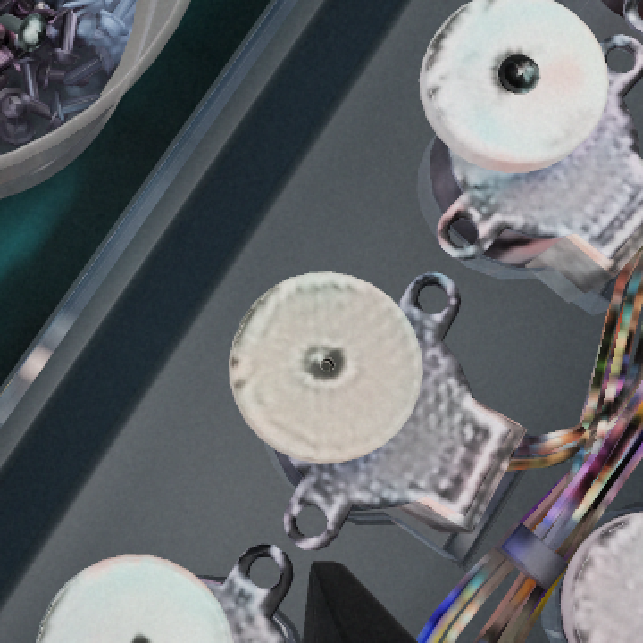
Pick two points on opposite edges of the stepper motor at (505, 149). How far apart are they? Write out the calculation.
Real span ≈ 2.5 cm
Edges: (430, 158), (637, 135)
Span in pixels = √((637 − 430)² + (158 − 135)²) = 208 px
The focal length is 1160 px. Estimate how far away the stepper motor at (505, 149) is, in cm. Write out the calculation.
Depth = focal length × real span ÷ span in pixels = 1160 × 2.5 ÷ 208 = 13.9 cm
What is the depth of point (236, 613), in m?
0.136
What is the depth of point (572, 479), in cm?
14.3
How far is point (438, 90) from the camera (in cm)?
13.8
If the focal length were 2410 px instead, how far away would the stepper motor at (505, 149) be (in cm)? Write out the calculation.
Depth = focal length × real span ÷ span in pixels = 2410 × 2.5 ÷ 208 = 29.0 cm
